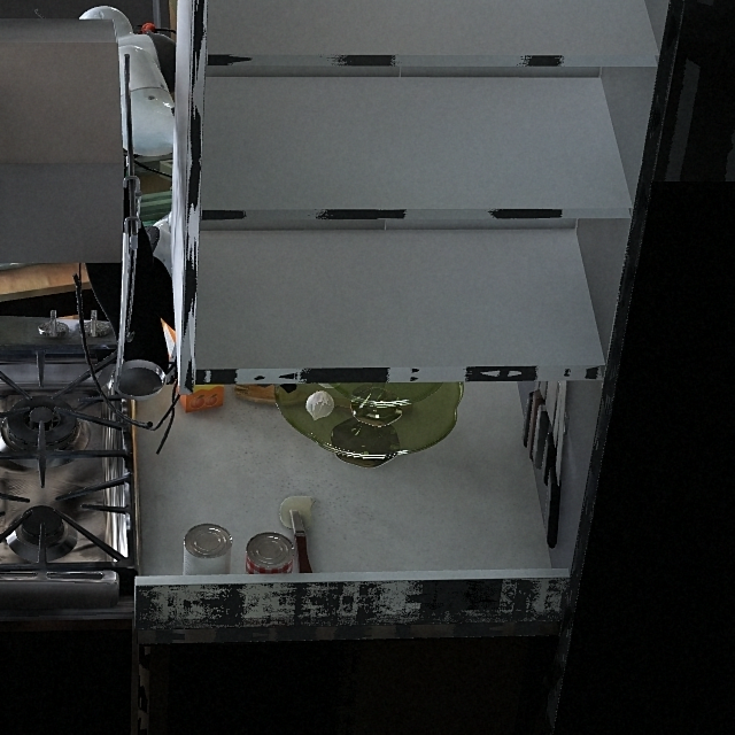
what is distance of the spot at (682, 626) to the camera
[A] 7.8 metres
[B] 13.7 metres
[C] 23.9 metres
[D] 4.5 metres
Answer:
D
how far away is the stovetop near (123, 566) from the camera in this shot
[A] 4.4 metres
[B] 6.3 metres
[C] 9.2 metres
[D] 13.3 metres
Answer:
A
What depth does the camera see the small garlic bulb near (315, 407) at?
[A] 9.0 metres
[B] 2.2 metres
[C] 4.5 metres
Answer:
C
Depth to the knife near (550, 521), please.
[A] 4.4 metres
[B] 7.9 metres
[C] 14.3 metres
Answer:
A
